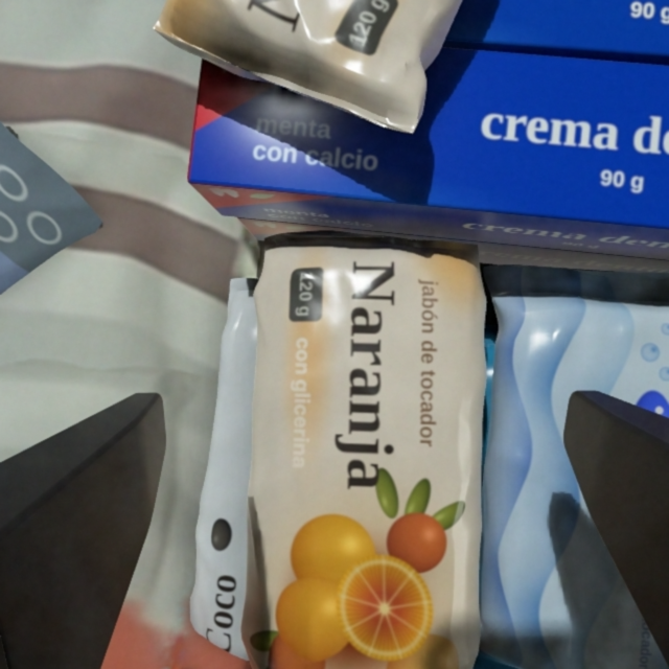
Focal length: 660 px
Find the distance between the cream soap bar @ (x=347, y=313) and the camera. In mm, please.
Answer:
153 mm
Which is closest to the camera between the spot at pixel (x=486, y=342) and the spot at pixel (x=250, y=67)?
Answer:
the spot at pixel (x=250, y=67)
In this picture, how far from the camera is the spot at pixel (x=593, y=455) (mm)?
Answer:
102 mm
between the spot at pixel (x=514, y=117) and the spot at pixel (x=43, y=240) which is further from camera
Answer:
the spot at pixel (x=43, y=240)
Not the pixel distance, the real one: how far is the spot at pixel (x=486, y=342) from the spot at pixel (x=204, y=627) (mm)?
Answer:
113 mm
